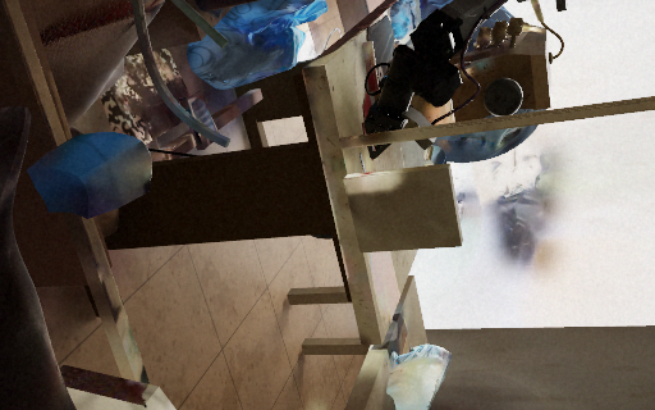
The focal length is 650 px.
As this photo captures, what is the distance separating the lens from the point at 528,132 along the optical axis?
1.886 metres

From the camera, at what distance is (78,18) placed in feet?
3.427

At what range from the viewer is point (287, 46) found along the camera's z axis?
85.45 inches

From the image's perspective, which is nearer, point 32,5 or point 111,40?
point 32,5

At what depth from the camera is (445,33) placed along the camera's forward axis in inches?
44.16

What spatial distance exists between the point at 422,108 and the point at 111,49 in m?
0.607

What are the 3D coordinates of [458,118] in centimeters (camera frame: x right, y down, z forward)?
(27.6, -18.2, 135.7)

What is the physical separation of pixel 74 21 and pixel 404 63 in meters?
0.552

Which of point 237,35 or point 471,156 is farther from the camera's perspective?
point 237,35

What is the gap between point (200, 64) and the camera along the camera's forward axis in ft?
6.939

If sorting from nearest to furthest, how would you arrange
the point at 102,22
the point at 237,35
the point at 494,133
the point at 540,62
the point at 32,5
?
the point at 32,5 < the point at 102,22 < the point at 540,62 < the point at 494,133 < the point at 237,35

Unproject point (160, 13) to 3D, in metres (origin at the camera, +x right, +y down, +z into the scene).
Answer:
(-0.334, -0.383, 1.291)

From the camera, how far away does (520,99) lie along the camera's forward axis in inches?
50.18

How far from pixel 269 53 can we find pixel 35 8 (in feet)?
3.961

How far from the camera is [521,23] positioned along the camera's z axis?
130.9 centimetres

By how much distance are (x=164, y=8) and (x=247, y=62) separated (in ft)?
2.873

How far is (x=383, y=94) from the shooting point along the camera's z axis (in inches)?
46.07
